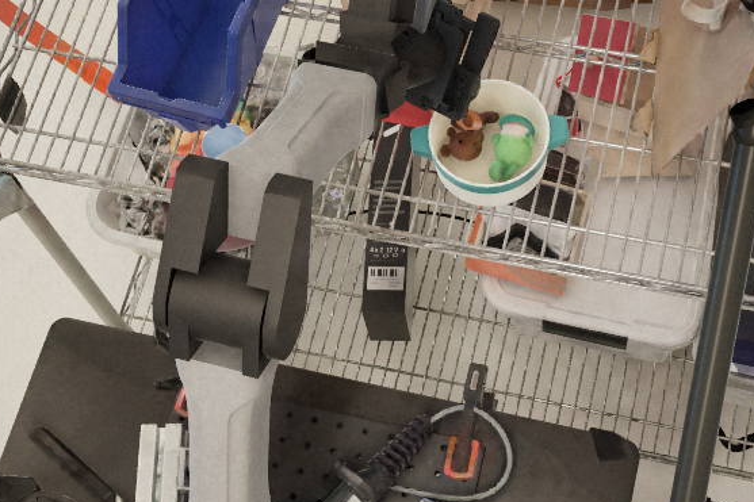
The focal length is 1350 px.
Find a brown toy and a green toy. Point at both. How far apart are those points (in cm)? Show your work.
Brown toy: pixel (463, 140), depth ≈ 142.4 cm
Green toy: pixel (516, 141), depth ≈ 141.2 cm
Difference in the image plane ≈ 5.5 cm
Depth difference = 142.4 - 141.2 = 1.2 cm
Straight-line distance = √(difference in the image plane² + depth difference²) = √(5.5² + 1.2²) = 5.6 cm
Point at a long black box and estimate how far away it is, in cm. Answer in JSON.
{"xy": [393, 288], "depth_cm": 191.1}
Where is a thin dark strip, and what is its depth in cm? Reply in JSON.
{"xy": [52, 440], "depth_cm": 132.3}
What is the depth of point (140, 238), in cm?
195.6
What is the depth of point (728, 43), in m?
1.29
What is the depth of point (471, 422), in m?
1.26
